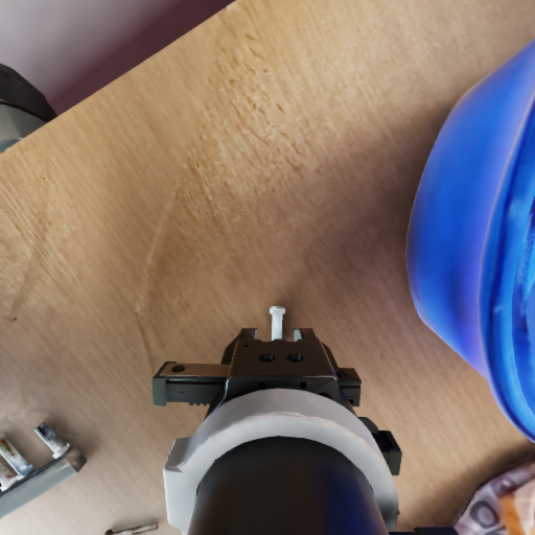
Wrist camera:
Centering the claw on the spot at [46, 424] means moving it 0.19 meters left and 0.09 meters down.
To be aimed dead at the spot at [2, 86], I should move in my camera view up.
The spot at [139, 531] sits 0.23 meters from the gripper's fingertips.
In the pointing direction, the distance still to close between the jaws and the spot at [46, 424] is 0.01 meters.
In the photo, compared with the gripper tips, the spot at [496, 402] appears lower.
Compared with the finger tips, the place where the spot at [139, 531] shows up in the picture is lower.
